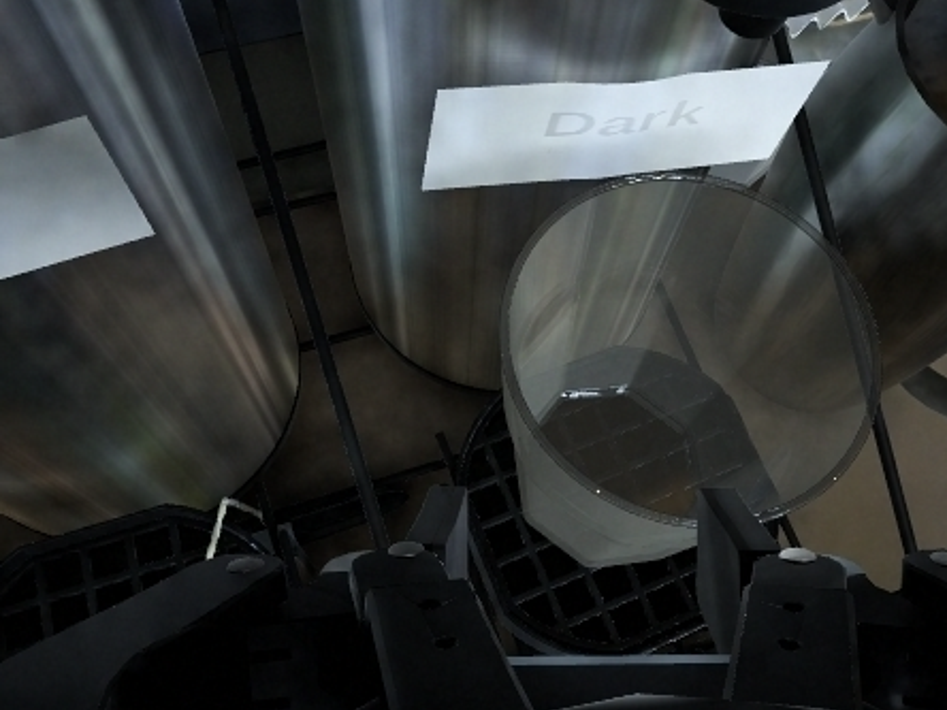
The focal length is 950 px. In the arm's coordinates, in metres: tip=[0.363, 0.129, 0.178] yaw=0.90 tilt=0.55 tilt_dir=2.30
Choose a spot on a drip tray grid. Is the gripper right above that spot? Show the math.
Drip tray grid: pixel (173, 534)
Where the gripper would land: (523, 625)
Error right in the image ~ -0.115 m
Error up in the image ~ 0.029 m
Image right, in the arm's axes = (cos(yaw), sin(yaw)) = (cos(0.90), sin(0.90)) = (0.622, 0.783)
Image up, in the arm's axes = (-sin(yaw), cos(yaw)) = (-0.783, 0.622)
Move = error right * image right + error up * image up = -0.115 * (0.622, 0.783) + 0.029 * (-0.783, 0.622) = (-0.094, -0.072) m
Goal = tip + move = (0.363, 0.129) + (-0.094, -0.072) = (0.269, 0.057) m
Distance to move = sqrt((-0.094)**2 + (-0.072)**2) = 0.118 m
Lined up (within 0.02 m)? 0.118 >= 0.02, so no
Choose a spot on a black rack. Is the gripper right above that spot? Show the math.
Black rack: pixel (370, 504)
Where the gripper would land: (523, 625)
Error right in the image ~ -0.051 m
Error up in the image ~ 0.035 m
Image right, in the arm's axes = (cos(yaw), sin(yaw)) = (cos(0.90), sin(0.90)) = (0.622, 0.783)
Image up, in the arm's axes = (-sin(yaw), cos(yaw)) = (-0.783, 0.622)
Move = error right * image right + error up * image up = -0.051 * (0.622, 0.783) + 0.035 * (-0.783, 0.622) = (-0.059, -0.018) m
Goal = tip + move = (0.363, 0.129) + (-0.059, -0.018) = (0.304, 0.111) m
Distance to move = sqrt((-0.059)**2 + (-0.018)**2) = 0.062 m
Lined up (within 0.02 m)? 0.062 >= 0.02, so no
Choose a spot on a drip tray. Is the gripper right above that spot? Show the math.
Drip tray: pixel (148, 517)
Where the gripper would land: (523, 625)
Error right in the image ~ -0.124 m
Error up in the image ~ 0.033 m
Image right, in the arm's axes = (cos(yaw), sin(yaw)) = (cos(0.90), sin(0.90)) = (0.622, 0.783)
Image up, in the arm's axes = (-sin(yaw), cos(yaw)) = (-0.783, 0.622)
Move = error right * image right + error up * image up = -0.124 * (0.622, 0.783) + 0.033 * (-0.783, 0.622) = (-0.103, -0.077) m
Goal = tip + move = (0.363, 0.129) + (-0.103, -0.077) = (0.260, 0.052) m
Distance to move = sqrt((-0.103)**2 + (-0.077)**2) = 0.129 m
Lined up (within 0.02 m)? 0.129 >= 0.02, so no
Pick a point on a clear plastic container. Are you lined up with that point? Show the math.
Clear plastic container: pixel (732, 344)
Where the gripper would land: (523, 625)
Error right in the image ~ 0.058 m
Error up in the image ~ 0.077 m
Image right, in the arm's axes = (cos(yaw), sin(yaw)) = (cos(0.90), sin(0.90)) = (0.622, 0.783)
Image up, in the arm's axes = (-sin(yaw), cos(yaw)) = (-0.783, 0.622)
Move = error right * image right + error up * image up = 0.058 * (0.622, 0.783) + 0.077 * (-0.783, 0.622) = (-0.024, 0.093) m
Goal = tip + move = (0.363, 0.129) + (-0.024, 0.093) = (0.339, 0.222) m
Distance to move = sqrt((-0.024)**2 + 0.093**2) = 0.096 m
Lined up (within 0.02 m)? 0.096 >= 0.02, so no
